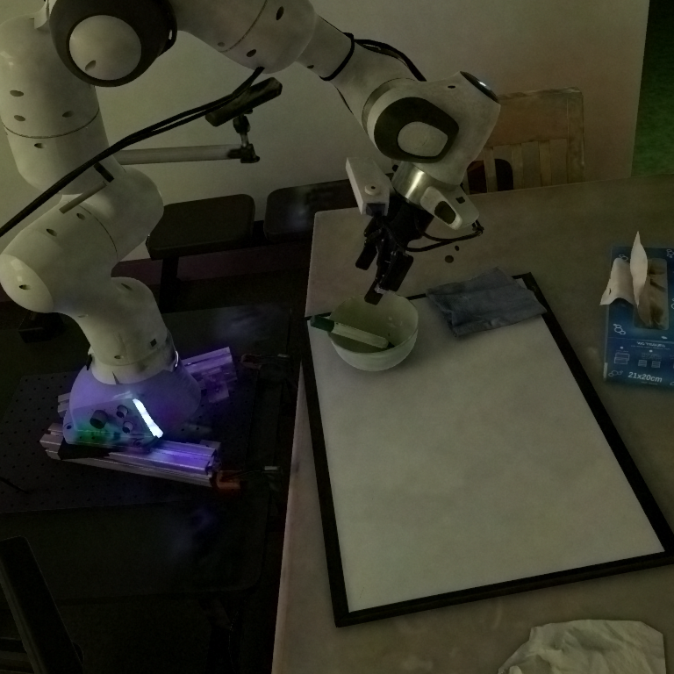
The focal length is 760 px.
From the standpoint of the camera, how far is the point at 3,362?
148.4cm

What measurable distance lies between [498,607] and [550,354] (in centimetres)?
43.4

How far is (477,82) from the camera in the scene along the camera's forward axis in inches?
38.56

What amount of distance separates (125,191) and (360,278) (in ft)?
1.949

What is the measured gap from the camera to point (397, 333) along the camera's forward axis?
129.5cm

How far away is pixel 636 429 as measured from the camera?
1.112m

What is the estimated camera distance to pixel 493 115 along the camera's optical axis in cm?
99.0

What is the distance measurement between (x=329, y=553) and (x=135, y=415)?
36.6 centimetres

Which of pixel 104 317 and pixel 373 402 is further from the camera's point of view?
pixel 373 402

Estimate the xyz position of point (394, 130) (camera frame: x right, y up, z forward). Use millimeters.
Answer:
(72, 259, 947)

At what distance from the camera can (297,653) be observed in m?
0.947

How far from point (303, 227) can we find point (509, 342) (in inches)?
42.52

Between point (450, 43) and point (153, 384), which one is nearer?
point (153, 384)

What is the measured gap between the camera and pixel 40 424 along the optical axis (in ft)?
4.344

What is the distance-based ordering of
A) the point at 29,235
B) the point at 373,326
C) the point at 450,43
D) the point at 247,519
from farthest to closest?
1. the point at 450,43
2. the point at 373,326
3. the point at 247,519
4. the point at 29,235

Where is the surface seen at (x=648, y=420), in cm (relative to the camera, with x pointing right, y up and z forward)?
(45.1, -12.1, 112.1)

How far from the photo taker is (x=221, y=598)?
1600mm
